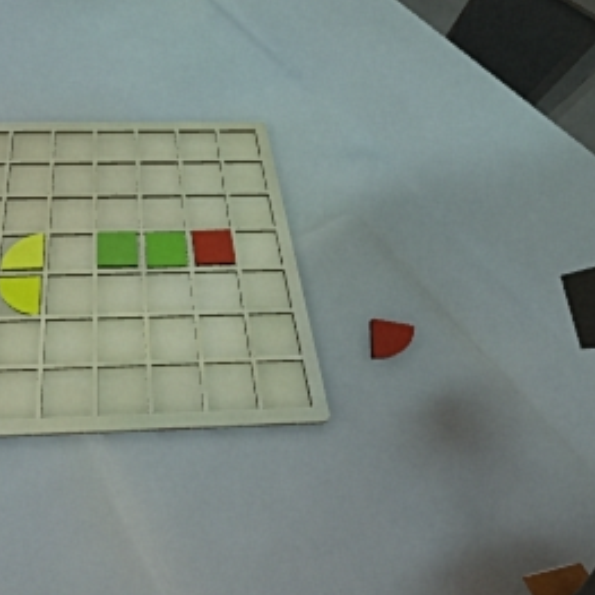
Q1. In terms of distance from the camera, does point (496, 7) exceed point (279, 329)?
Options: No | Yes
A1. Yes

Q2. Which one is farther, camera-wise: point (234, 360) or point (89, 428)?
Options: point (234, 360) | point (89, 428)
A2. point (234, 360)

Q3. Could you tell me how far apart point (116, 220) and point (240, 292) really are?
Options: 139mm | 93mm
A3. 93mm

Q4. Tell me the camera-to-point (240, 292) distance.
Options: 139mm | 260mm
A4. 260mm

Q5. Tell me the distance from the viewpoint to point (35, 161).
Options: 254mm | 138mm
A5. 254mm

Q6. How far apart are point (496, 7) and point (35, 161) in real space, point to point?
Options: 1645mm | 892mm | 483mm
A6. 483mm

